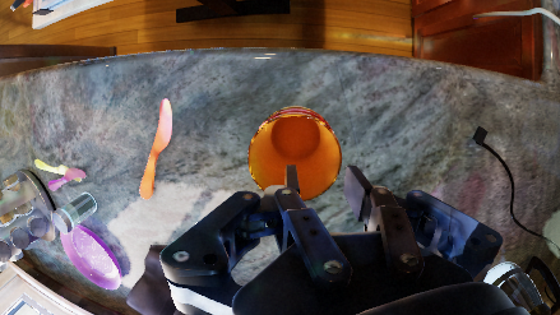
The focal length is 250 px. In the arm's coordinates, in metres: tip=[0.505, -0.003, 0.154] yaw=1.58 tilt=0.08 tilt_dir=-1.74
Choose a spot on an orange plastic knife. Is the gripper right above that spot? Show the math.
Orange plastic knife: pixel (162, 143)
Spot straight below the gripper: (311, 134)
Offset right in the image ≈ -0.206 m
Offset up in the image ≈ -0.035 m
Image right, in the arm's axes = (cos(yaw), sin(yaw)) = (cos(1.58), sin(1.58)) = (-0.009, 1.000)
Image up, in the arm's axes = (-sin(yaw), cos(yaw)) = (-1.000, -0.009)
Move = offset right × image right + offset up × image up = -0.206 × (-0.009, 1.000) + (-0.035) × (-1.000, -0.009) = (0.037, -0.206) m
New position = tip + move = (0.505, -0.003) + (0.037, -0.206) = (0.542, -0.209) m
Length of the move = √(0.037² + (-0.206)²) = 0.209 m
Lined up (within 0.02 m)? 0.209 ≥ 0.02, so no
